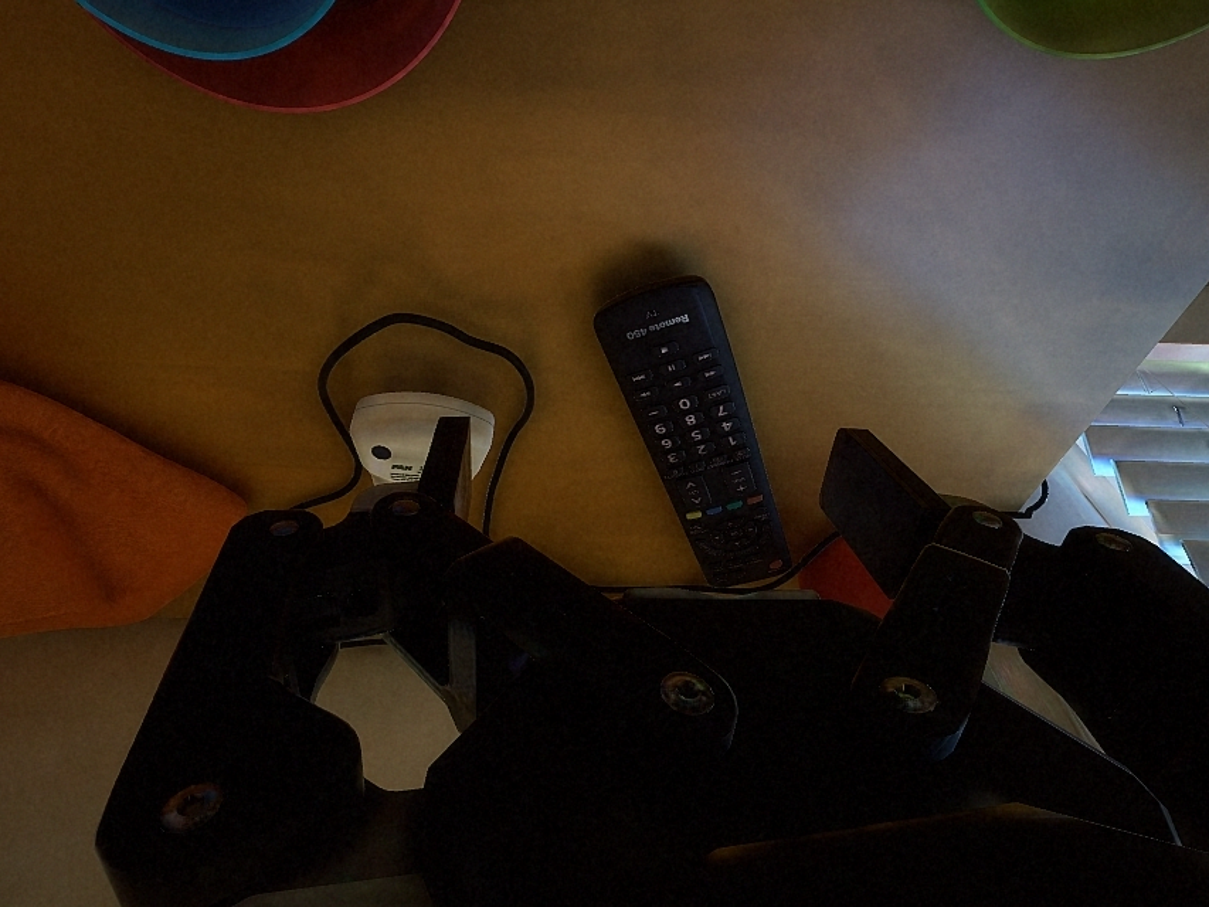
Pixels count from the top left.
> What width must the gripper clear to close on the black remote control?
(A) 2.0 in
(B) 4.4 in
A
> Give me the direct distance from the black remote control at pixel column 690, row 428 to the black cable at pixel column 321, row 379.
(A) 11.2 in
(B) 6.6 in
(C) 18.9 in
(D) 31.9 in
B
